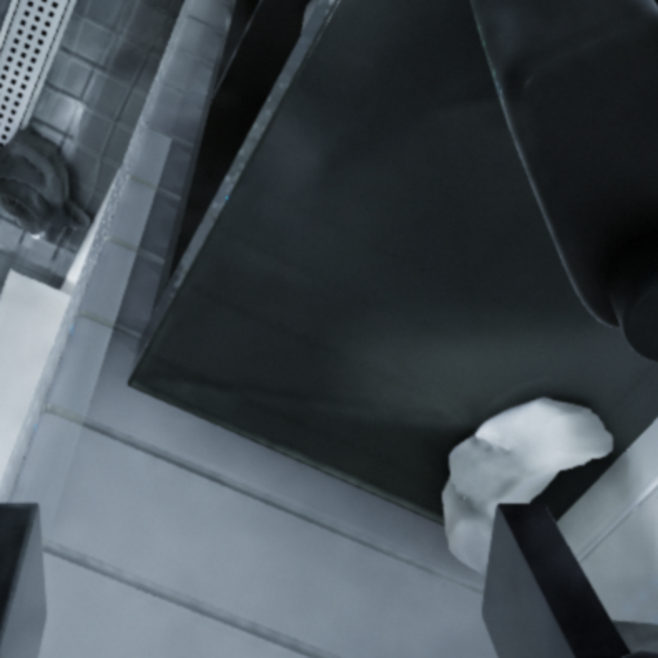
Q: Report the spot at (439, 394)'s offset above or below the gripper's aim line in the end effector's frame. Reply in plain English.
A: The up/down offset of the spot at (439, 394) from the tool axis, in gripper coordinates, is 106 millimeters down.
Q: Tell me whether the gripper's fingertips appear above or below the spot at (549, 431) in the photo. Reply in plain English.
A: In the photo, the gripper's fingertips are below the spot at (549, 431).
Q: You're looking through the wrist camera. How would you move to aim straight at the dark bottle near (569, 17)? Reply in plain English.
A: You'd go 74 millimeters to the right and 67 millimeters up.
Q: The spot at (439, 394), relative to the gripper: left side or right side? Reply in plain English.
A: I'm going with right.
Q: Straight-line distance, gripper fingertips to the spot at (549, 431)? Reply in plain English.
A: 309 millimeters.
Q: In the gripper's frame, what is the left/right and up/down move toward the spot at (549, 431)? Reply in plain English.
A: To line the gripper up with the spot at (549, 431) in its own frame, it should move 138 millimeters to the right and 112 millimeters down.
